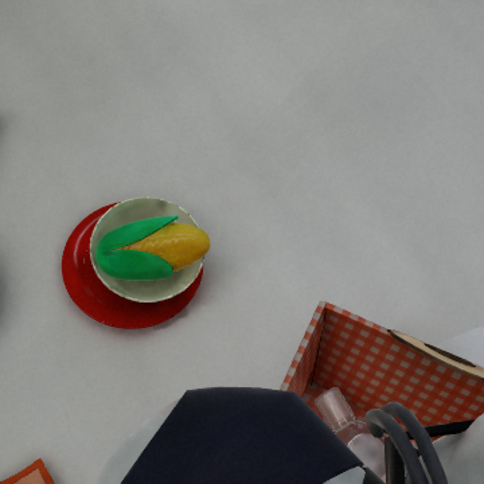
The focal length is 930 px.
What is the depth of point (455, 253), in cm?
72.7
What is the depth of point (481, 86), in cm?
80.1
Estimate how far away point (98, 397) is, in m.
0.641
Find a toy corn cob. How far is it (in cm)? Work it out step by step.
Pixel: (124, 244)
Edge pixels: (95, 258), (209, 239)
Size in pixels = √((209 − 95)² + (258 − 239)²) = 116 px
Physical size ≈ 7.9 cm
Distance = focal length × physical size ÷ size in pixels = 930 × 7.9 ÷ 116 = 63.3 cm
